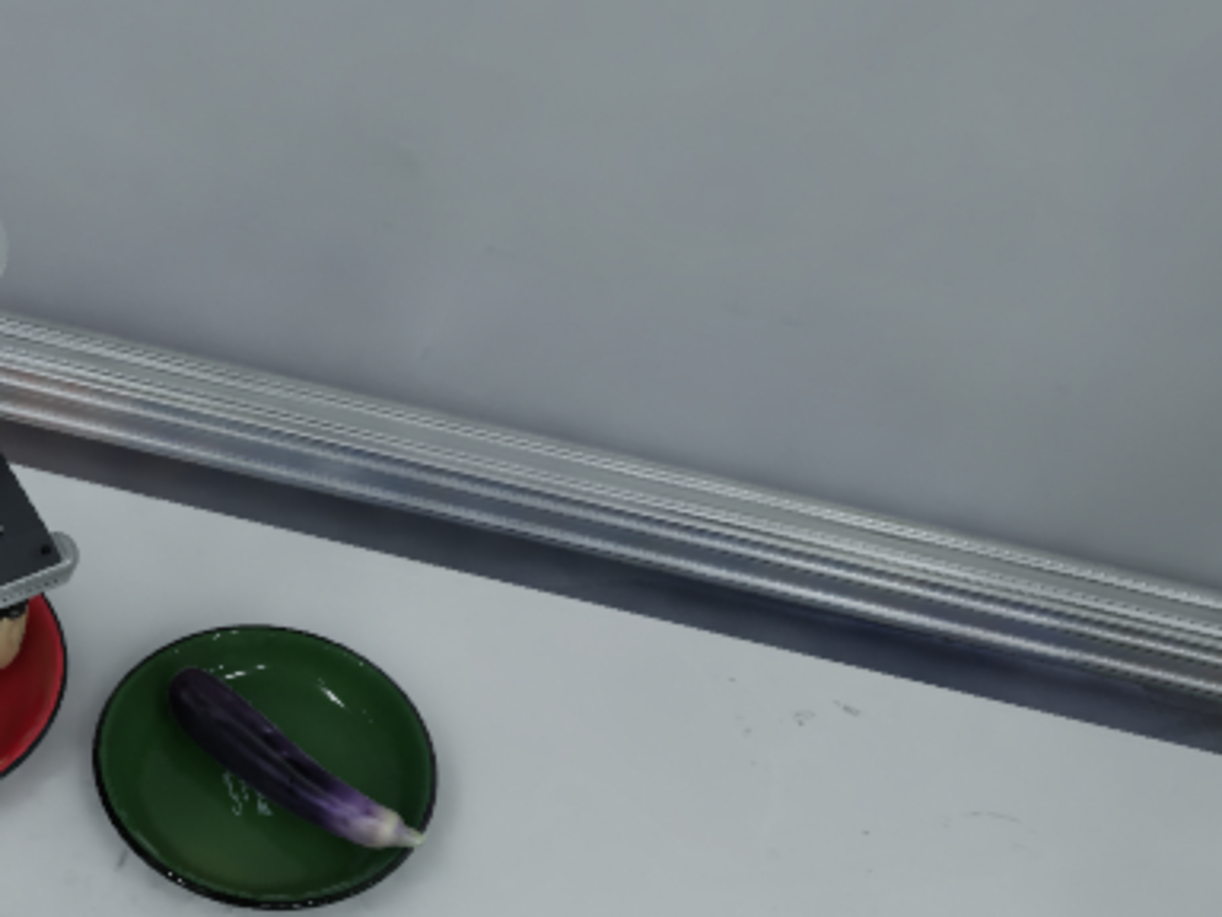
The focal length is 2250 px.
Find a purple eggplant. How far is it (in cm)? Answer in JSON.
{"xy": [332, 803], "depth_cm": 142.1}
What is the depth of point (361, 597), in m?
1.597
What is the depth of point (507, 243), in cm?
164.6
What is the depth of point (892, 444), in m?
1.717
